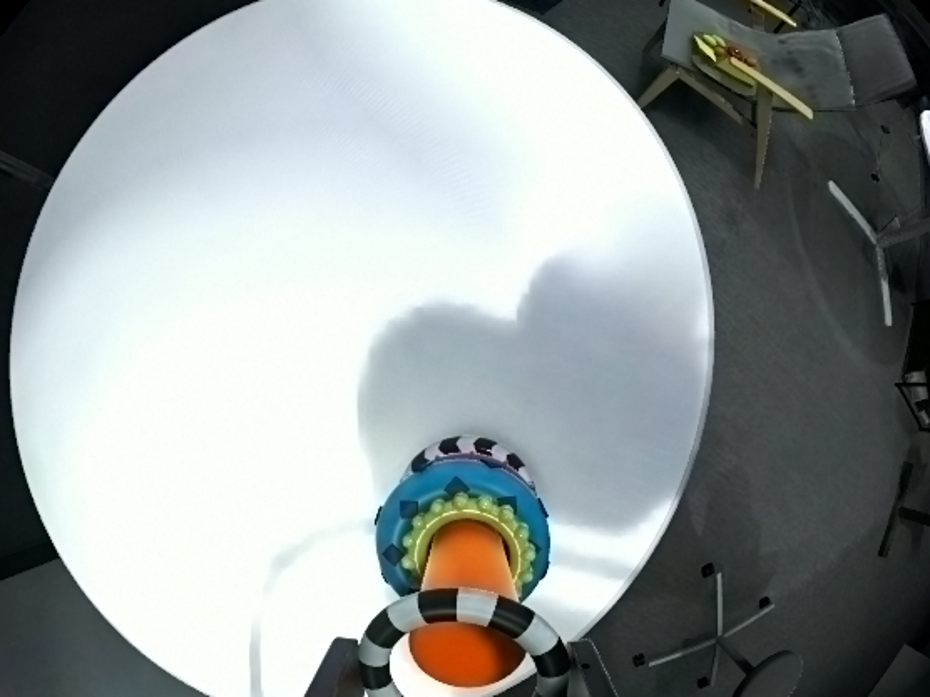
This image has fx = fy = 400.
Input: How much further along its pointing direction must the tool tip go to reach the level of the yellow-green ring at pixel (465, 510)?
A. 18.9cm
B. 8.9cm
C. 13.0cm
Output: B
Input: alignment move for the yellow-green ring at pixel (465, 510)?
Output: Right 0.0cm, up 2.0cm.
